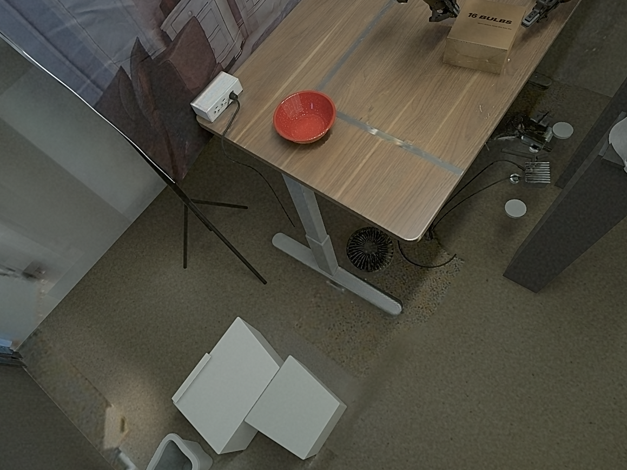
Camera distance of the brown cardboard package at (470, 45)? Round it.
Answer:
1.0 m
Depth to the red bowl at (303, 121), please. Round it.
Answer:
1.1 m
how much further is the floor fan at (365, 251) than the white case at (291, 408) from the cam
Round it.
Answer:
0.4 m
Given the white power strip box at (212, 96) and point (238, 231), return the one farther from the camera.
Answer:
point (238, 231)
Could you tell me how far apart the brown cardboard package at (470, 45) and the white power strip box at (212, 96) really are? Round it.
Answer:
0.7 m
What's the camera's distance to point (256, 350)? Round it.
Answer:
1.5 m
